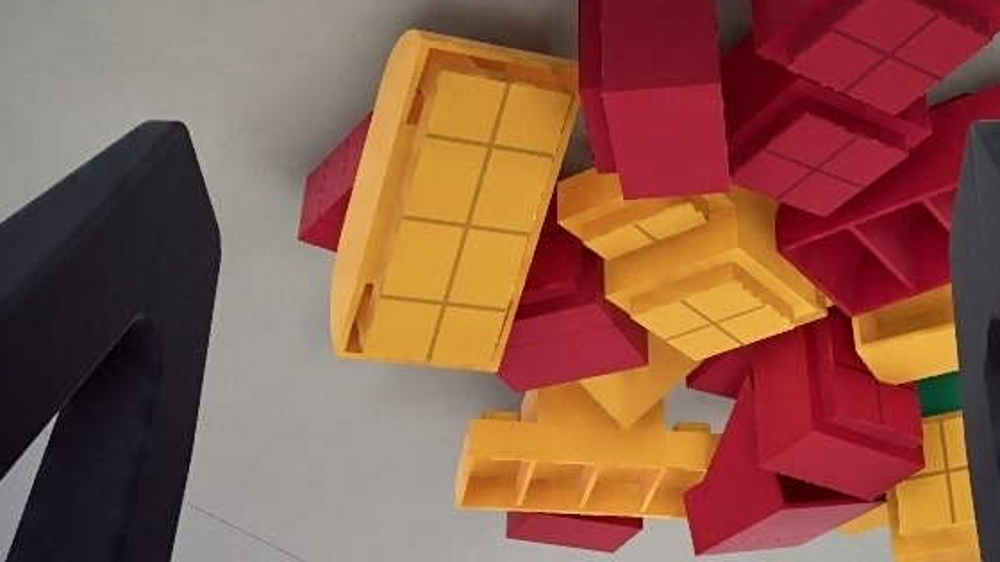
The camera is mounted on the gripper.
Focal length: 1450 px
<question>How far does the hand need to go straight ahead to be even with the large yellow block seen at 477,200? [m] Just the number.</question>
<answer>0.103</answer>
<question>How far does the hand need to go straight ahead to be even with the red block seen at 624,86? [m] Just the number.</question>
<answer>0.097</answer>
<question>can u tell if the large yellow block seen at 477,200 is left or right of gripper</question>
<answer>left</answer>
